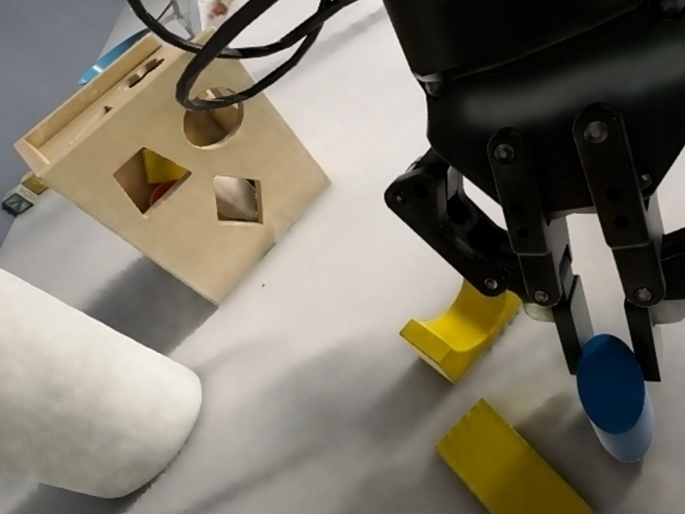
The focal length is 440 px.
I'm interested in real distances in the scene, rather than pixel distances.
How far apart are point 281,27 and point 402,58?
38.1 centimetres

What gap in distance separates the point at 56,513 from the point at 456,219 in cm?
32.8

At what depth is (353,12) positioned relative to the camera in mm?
642

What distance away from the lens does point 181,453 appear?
293 millimetres

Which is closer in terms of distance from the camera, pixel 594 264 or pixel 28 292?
pixel 594 264

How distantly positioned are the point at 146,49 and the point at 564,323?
15.83 inches

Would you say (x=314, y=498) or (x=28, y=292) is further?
(x=28, y=292)

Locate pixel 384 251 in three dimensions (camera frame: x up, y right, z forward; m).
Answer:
(0.003, 0.034, 0.305)

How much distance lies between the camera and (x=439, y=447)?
6.91 inches

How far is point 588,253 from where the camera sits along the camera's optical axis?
217 mm

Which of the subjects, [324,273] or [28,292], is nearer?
[28,292]

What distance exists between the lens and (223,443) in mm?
279

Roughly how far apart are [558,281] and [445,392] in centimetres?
9.7

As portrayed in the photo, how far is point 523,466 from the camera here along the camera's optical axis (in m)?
0.163

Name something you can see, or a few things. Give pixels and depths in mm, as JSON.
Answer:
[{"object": "yellow arch block", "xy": [466, 321], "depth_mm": 225}, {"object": "shape sorter box", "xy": [77, 160], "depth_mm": 290}, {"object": "blue cylindrical block", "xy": [619, 398], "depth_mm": 140}, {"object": "yellow wedge", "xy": [479, 437], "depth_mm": 172}]

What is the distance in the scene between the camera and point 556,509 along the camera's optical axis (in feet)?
0.507

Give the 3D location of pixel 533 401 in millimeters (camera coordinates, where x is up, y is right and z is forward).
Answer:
(-67, 90, 189)

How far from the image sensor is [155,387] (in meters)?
0.286
